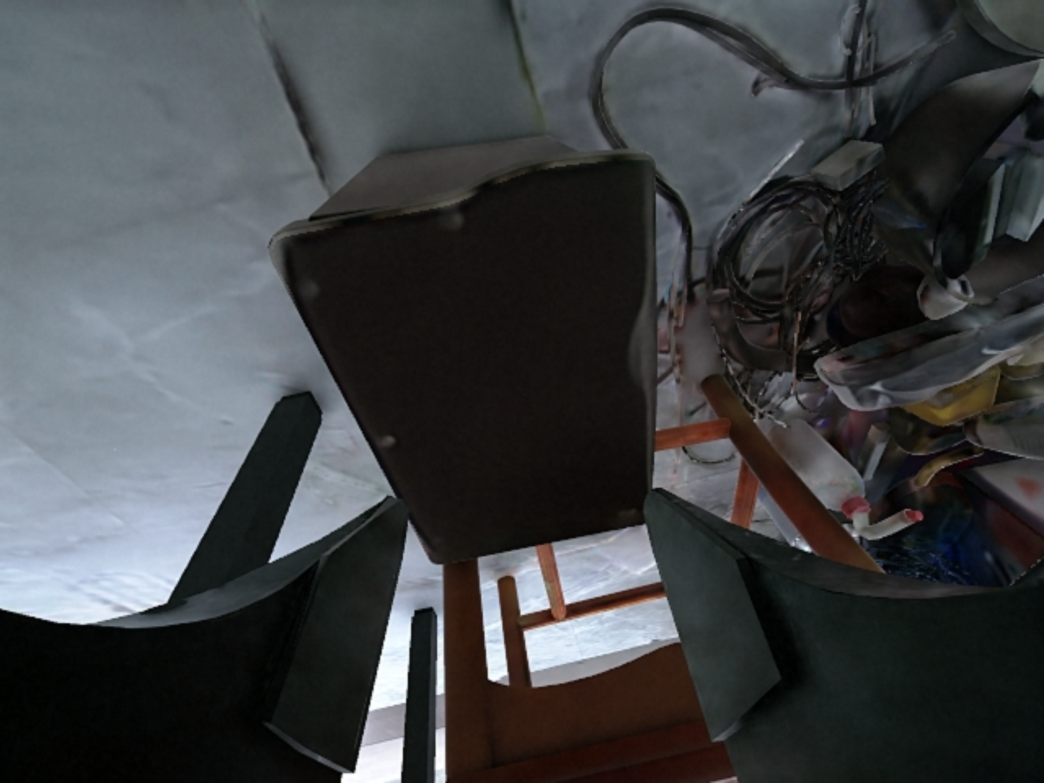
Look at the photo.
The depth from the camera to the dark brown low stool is 266 mm.
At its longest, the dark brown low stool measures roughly 349 mm.
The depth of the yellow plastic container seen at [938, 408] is 564 mm.
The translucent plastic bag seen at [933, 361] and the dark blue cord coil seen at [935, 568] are 322 mm apart.
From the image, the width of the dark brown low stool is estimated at 209 mm.
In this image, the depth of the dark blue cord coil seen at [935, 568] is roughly 608 mm.
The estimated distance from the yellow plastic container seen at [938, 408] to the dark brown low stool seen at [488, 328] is 641 mm.
